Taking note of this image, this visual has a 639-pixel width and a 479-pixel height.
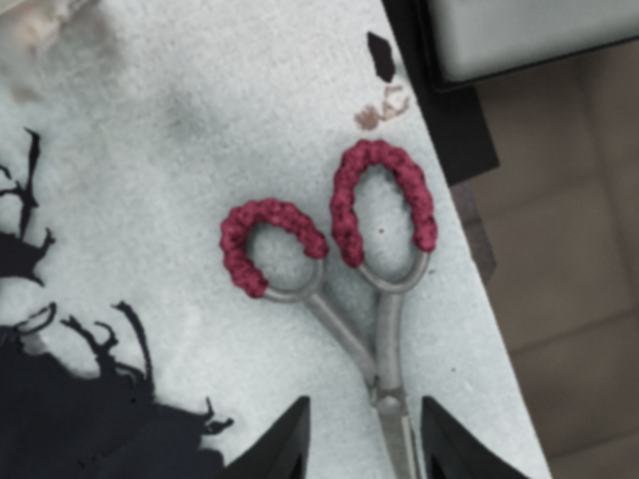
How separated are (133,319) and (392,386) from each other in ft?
0.413

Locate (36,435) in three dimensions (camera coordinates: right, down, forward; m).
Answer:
(-0.125, 0.089, 0.179)

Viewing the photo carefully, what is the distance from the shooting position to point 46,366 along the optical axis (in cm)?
18.4

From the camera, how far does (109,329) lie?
0.176 metres

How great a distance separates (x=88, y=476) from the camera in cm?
18.0

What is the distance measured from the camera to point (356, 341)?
0.153 metres

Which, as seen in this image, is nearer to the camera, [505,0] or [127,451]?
[127,451]

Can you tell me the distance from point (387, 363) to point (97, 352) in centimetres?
14.0

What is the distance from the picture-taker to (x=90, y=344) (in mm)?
180

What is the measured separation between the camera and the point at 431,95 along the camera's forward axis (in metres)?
0.772

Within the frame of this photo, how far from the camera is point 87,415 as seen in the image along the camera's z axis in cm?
18.1

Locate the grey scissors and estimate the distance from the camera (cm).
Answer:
[400, 447], 17.0 cm

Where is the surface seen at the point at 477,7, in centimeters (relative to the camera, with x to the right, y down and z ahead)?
(29.8, -43.3, 54.3)

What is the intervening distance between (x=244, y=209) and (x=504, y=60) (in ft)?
2.218

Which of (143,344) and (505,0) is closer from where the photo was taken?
(143,344)

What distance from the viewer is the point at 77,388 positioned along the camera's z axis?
183 millimetres

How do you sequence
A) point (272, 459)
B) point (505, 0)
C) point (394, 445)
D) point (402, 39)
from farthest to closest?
1. point (402, 39)
2. point (505, 0)
3. point (394, 445)
4. point (272, 459)

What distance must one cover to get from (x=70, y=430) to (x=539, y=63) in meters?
0.890
